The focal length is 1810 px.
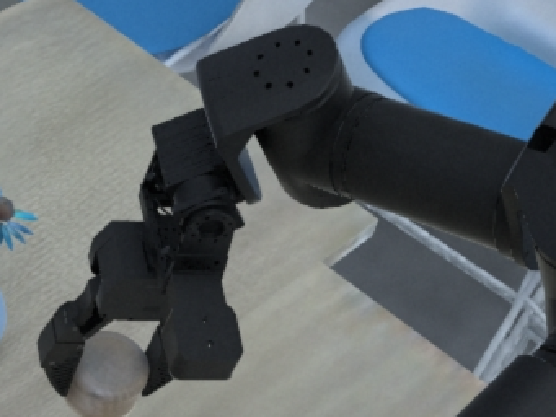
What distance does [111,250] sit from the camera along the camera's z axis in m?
1.339

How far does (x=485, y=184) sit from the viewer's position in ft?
3.861

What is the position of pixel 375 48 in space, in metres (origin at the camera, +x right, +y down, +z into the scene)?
(0.142, -0.233, 2.633)

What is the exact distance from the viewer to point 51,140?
6.435 feet

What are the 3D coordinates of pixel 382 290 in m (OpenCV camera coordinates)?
(0.174, 0.138, 3.026)

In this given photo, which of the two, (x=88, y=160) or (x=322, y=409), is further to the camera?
(x=88, y=160)

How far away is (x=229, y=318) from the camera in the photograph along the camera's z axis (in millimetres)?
1279

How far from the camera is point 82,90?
2.034 m

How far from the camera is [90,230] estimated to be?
187.5cm

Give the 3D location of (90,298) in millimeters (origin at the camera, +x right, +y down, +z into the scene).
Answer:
(-142, 68, 1365)

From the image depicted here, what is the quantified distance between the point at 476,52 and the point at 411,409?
3.317 feet

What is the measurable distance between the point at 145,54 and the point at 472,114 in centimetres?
63.6

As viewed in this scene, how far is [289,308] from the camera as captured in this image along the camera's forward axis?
1.860 meters

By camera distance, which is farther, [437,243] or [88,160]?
[437,243]

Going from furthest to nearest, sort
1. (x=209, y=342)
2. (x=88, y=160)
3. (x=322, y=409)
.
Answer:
(x=88, y=160)
(x=322, y=409)
(x=209, y=342)

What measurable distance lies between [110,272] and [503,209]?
31.9 centimetres

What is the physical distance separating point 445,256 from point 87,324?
1.344 meters

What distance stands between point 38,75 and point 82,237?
25.6 cm

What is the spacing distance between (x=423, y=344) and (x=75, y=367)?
54.1 centimetres

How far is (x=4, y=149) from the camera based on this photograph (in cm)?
193.4

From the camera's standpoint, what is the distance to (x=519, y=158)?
1.134 metres

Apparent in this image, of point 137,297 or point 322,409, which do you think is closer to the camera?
point 137,297

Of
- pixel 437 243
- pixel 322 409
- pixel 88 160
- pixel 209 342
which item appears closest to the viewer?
pixel 209 342
